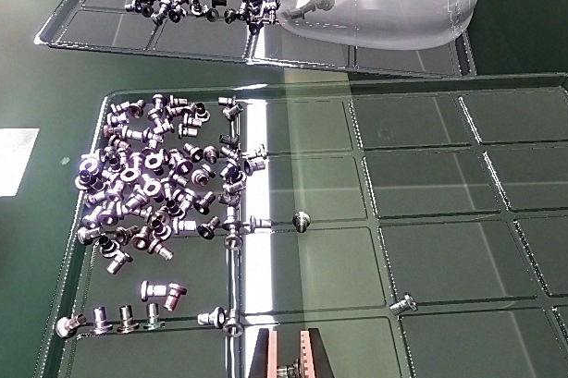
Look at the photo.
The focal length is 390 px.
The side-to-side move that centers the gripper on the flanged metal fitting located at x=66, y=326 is ten centimetres left.
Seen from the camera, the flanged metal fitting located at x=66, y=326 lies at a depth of seventeen centimetres.
